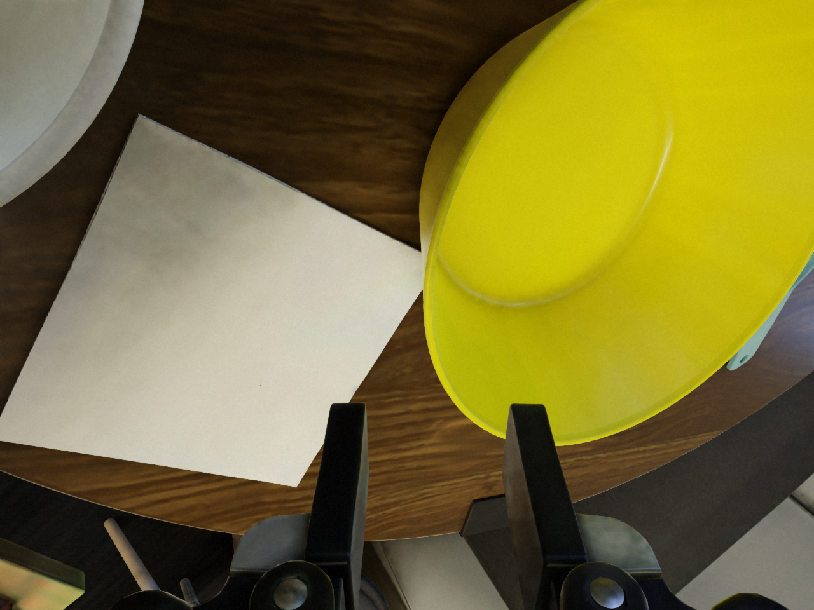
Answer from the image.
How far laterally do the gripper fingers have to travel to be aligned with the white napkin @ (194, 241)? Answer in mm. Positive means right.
-75
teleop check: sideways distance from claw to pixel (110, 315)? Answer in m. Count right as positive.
-0.103
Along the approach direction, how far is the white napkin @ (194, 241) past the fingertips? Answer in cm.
8.6
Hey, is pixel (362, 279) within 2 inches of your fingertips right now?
No
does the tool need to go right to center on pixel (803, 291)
Yes
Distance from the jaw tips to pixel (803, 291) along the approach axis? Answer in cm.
23.6
